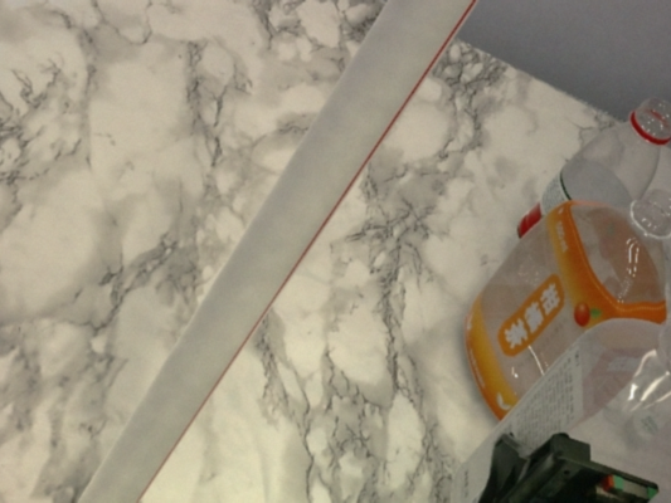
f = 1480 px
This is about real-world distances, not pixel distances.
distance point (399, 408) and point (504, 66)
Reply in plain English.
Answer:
The segment joining point (399, 408) and point (504, 66) has a length of 417 mm.
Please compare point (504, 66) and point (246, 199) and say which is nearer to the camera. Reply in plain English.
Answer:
Measured from the camera, the closer of point (504, 66) and point (246, 199) is point (246, 199).
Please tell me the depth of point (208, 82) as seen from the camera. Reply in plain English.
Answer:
In camera coordinates, point (208, 82) has a depth of 1091 mm.
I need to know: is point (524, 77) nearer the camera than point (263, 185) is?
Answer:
nope
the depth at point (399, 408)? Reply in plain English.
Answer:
Point (399, 408) has a depth from the camera of 966 mm.
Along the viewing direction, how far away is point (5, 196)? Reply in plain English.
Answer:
Point (5, 196) appears at a camera distance of 935 mm.
